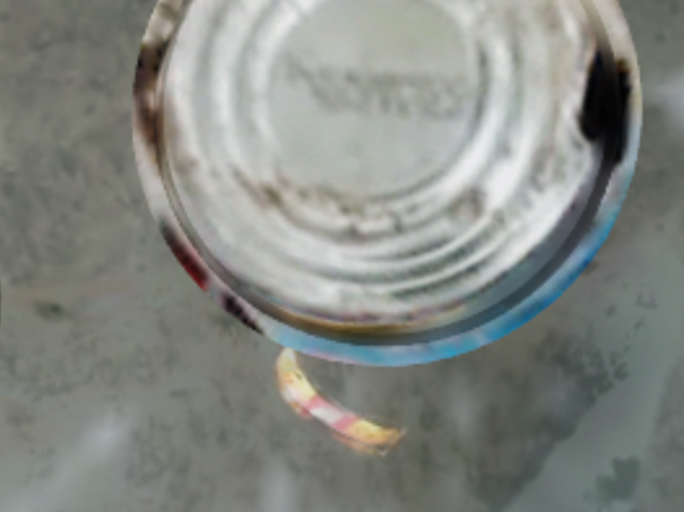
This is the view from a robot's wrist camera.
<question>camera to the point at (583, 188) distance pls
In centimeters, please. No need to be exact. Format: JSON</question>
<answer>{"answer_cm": 18}</answer>
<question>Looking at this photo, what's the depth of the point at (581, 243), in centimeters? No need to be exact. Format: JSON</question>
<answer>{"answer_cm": 18}</answer>
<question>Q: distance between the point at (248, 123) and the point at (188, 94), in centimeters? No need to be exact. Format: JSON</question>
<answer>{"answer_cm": 1}</answer>
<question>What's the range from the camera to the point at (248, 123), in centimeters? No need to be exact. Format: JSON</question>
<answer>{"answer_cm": 18}</answer>
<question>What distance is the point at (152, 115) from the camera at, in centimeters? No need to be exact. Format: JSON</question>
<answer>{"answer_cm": 17}</answer>
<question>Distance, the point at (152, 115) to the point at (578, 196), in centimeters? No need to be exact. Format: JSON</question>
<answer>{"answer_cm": 7}</answer>
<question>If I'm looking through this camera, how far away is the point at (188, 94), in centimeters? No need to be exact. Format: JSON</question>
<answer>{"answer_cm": 18}</answer>
